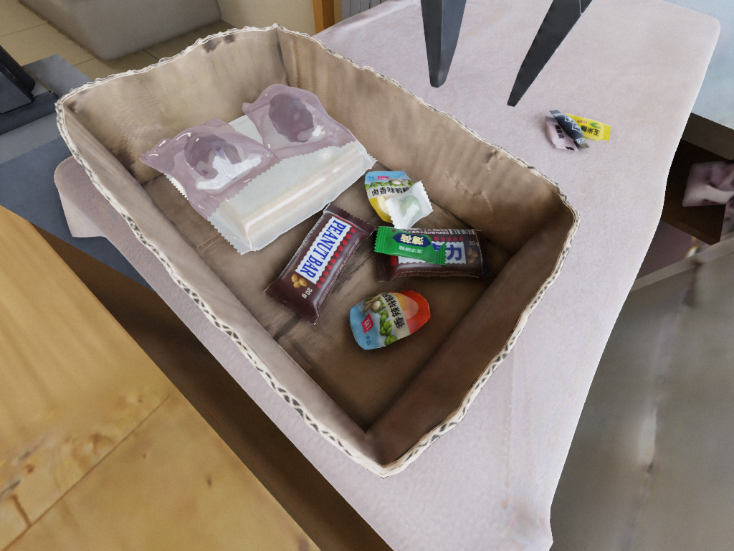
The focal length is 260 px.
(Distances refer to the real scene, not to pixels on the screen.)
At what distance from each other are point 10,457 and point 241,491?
30.0cm

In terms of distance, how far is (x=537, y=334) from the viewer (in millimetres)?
172

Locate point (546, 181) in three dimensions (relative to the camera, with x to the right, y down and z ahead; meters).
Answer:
(0.105, -0.055, 0.151)

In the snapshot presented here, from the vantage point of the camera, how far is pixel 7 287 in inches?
16.72

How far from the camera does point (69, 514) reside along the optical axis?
1.017ft

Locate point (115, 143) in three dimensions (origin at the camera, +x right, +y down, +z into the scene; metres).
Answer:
(-0.172, -0.090, 0.176)

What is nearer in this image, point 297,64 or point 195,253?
point 195,253

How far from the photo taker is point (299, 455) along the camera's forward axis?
54.0 cm

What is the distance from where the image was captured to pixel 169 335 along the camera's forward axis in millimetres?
551

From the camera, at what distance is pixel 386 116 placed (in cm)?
19.9

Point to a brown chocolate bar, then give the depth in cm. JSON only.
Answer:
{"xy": [469, 245], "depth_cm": 17.4}

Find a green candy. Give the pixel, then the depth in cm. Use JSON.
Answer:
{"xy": [386, 245], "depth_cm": 16.8}

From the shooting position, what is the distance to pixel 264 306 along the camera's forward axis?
16.3 centimetres

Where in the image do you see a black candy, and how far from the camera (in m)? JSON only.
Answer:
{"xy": [568, 128], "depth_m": 0.257}

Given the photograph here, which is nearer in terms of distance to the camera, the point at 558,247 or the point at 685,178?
the point at 558,247

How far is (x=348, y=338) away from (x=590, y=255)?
19.9cm

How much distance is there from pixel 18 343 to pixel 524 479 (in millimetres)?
658

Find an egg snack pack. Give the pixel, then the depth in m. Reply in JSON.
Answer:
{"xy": [386, 310], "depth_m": 0.148}

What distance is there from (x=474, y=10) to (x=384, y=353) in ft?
1.74

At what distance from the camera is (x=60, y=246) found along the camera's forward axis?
1.635ft

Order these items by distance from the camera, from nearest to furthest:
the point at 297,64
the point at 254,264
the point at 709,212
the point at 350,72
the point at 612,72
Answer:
the point at 254,264 < the point at 350,72 < the point at 297,64 < the point at 612,72 < the point at 709,212
